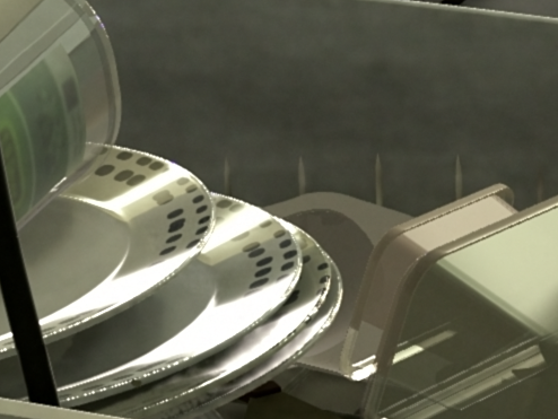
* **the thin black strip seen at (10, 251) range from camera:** 4.7 ft
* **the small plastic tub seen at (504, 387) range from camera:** 5.3 ft
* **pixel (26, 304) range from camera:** 4.7 ft
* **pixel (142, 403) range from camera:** 5.1 ft
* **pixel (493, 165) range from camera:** 5.9 ft
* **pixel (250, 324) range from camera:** 5.2 ft
